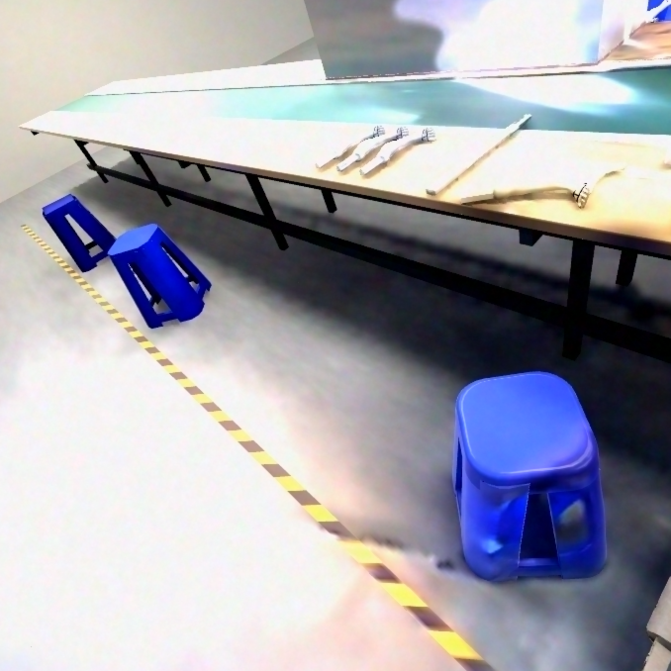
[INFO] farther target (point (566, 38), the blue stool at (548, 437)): point (566, 38)
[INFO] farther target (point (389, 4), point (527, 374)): point (389, 4)
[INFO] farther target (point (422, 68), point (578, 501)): point (422, 68)
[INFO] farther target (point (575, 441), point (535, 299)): point (535, 299)
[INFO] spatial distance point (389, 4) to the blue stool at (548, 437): 152.8 cm
